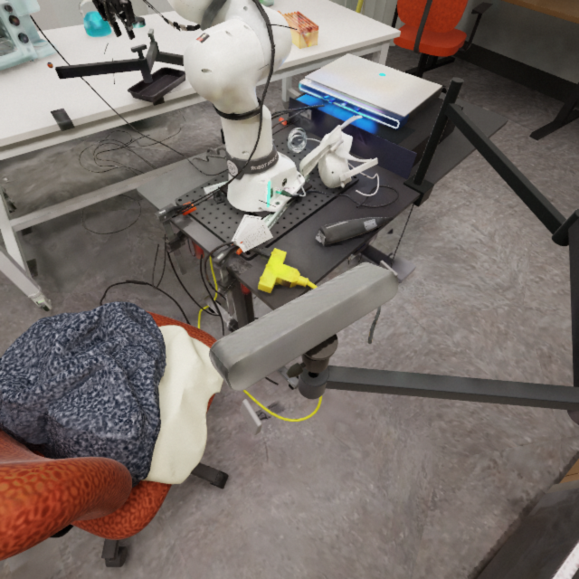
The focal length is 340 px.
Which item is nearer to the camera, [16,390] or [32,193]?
[16,390]

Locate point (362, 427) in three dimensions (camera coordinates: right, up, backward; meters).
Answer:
(0.286, -0.542, -1.345)

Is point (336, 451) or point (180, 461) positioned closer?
point (180, 461)

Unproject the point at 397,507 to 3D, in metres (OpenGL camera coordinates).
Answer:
(0.376, -0.757, -1.190)

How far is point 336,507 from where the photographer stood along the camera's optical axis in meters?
1.185

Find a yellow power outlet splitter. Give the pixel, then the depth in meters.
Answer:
(292, 276), 0.779 meters

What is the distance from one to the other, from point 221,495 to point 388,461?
61.8 cm

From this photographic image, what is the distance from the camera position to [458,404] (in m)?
1.406

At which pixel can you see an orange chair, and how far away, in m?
(31,506), 0.420 m

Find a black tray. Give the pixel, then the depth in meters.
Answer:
[165, 82], 1.342 meters

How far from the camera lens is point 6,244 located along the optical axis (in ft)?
5.239

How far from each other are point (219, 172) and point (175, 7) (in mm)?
456

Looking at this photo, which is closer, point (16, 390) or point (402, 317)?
point (16, 390)

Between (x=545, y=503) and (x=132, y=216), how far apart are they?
7.364ft

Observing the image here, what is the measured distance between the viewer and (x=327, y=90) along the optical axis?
3.646 ft

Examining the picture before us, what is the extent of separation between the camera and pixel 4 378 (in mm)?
744

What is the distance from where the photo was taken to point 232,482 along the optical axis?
1.223 metres

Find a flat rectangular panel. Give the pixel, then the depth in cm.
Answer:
(357, 87), 112.2 cm

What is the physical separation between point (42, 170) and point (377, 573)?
281.1 centimetres

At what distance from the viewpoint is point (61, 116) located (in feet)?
3.858

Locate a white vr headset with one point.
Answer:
(329,156)

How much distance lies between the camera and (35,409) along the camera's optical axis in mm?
698
